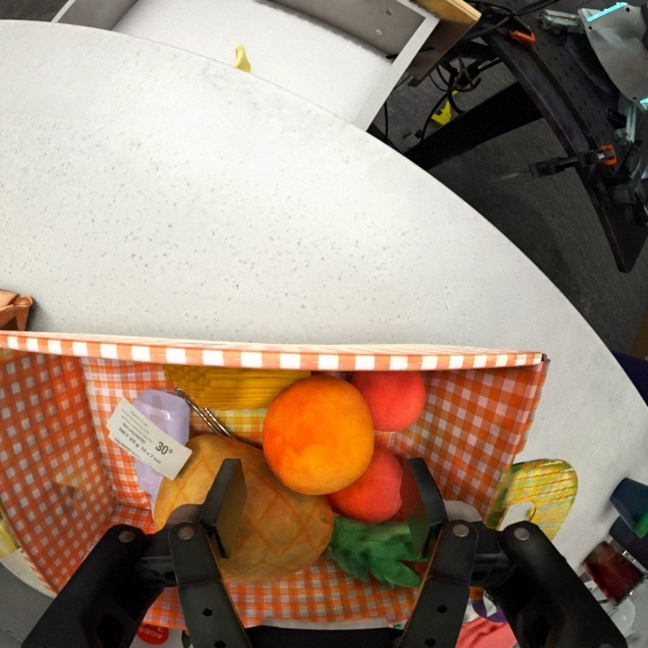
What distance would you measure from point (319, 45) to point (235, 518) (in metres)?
0.447

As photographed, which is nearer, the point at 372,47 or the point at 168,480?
the point at 168,480

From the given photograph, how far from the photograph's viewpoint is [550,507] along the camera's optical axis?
112 mm

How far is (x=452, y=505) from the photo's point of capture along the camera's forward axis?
0.090 metres

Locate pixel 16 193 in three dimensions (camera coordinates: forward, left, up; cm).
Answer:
(13.7, 21.7, 9.1)

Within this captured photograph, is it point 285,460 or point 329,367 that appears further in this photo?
point 285,460

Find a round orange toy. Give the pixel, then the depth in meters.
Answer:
(303,455), 0.125 meters

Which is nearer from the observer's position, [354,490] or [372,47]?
[354,490]

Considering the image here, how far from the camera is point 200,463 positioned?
0.484 feet

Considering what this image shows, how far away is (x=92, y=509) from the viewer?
158 mm

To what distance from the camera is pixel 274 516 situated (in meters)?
0.128

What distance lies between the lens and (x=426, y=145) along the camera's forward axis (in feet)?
2.307

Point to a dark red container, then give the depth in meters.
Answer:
(600, 555), 0.352 meters

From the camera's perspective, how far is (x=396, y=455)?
0.203 metres

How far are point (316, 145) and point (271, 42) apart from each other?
0.261 metres

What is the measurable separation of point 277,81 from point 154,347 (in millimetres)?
351

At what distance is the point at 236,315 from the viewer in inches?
7.14

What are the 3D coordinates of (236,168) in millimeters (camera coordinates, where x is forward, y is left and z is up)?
(163, 50, 89)

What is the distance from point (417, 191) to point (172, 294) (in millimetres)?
161
